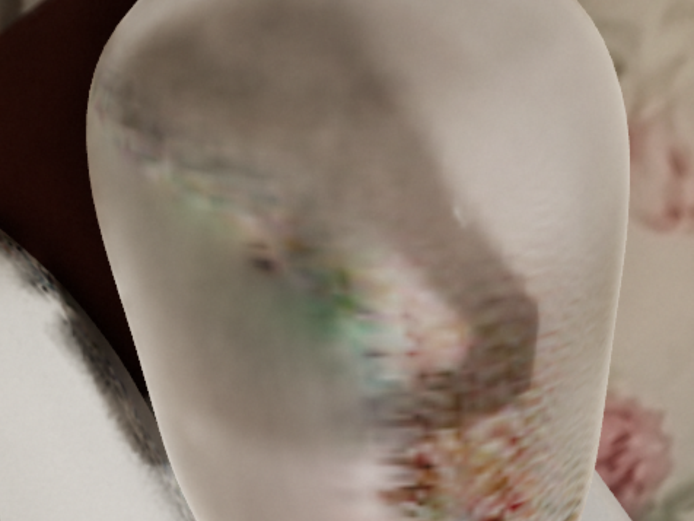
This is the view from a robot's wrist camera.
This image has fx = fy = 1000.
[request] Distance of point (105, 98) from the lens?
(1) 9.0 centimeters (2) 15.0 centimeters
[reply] 2
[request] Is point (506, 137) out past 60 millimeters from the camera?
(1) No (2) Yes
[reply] 2
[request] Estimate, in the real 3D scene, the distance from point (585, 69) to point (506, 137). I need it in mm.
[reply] 20 millimeters
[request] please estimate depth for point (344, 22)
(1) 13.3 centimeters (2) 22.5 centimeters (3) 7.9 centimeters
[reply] 1
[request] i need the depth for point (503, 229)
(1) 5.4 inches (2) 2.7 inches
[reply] 1
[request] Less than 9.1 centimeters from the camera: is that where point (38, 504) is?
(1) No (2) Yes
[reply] 1
